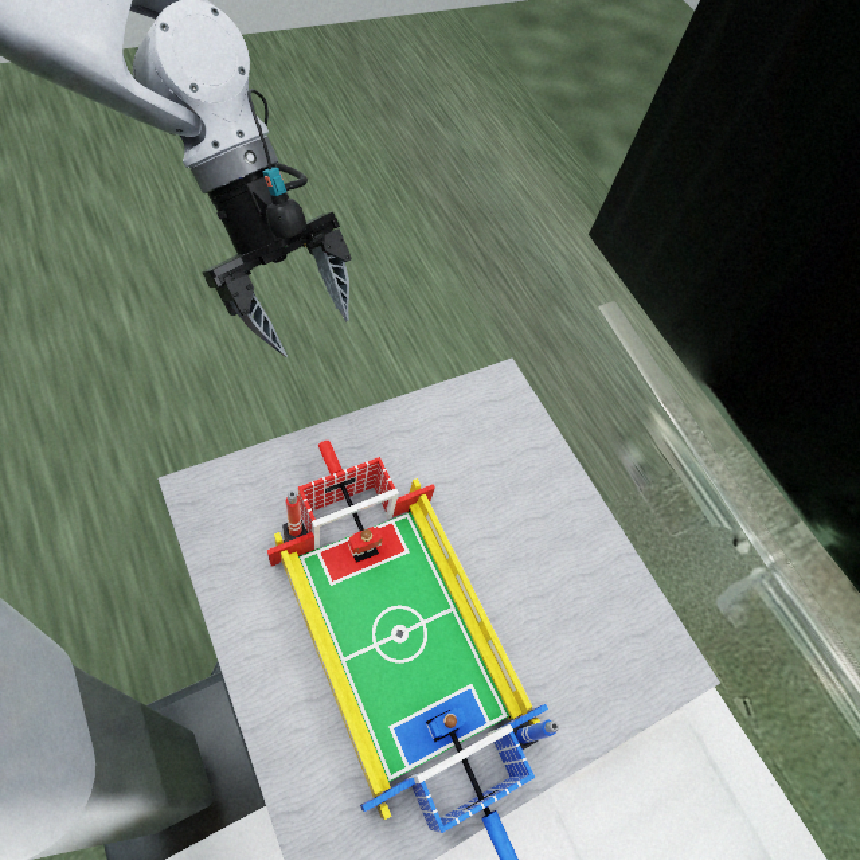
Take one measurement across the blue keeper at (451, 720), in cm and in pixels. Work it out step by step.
Actual span ≈ 3.5 cm
Edges: (430, 731), (464, 714)
Span in pixels = √((464 − 430)² + (731 − 714)²) = 38 px
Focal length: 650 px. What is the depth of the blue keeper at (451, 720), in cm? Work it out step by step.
Depth = focal length × actual span ÷ span in pixels = 650 × 3.5 ÷ 38 = 59.9 cm
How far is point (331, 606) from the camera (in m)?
0.656
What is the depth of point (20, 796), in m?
0.323
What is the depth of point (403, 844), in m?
0.573
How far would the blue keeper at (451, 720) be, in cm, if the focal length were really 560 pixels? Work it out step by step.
Depth = focal length × actual span ÷ span in pixels = 560 × 3.5 ÷ 38 = 51.6 cm
